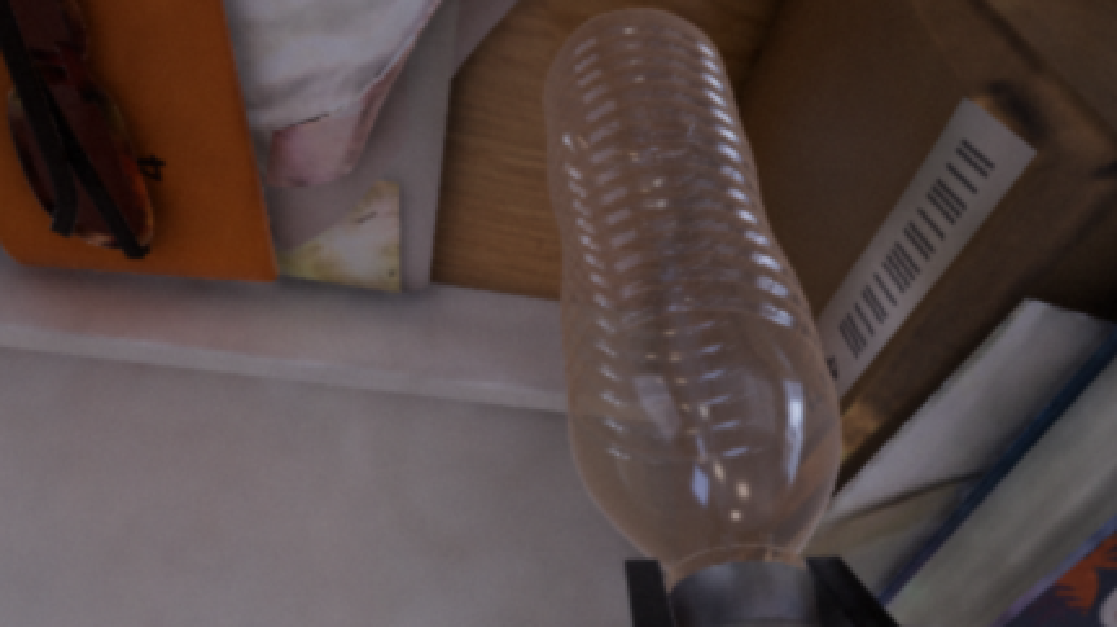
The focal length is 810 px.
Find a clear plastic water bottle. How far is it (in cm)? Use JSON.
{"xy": [706, 485], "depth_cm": 15.4}
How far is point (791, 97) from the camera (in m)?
0.264
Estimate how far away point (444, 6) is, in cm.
27.0
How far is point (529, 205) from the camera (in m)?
0.350
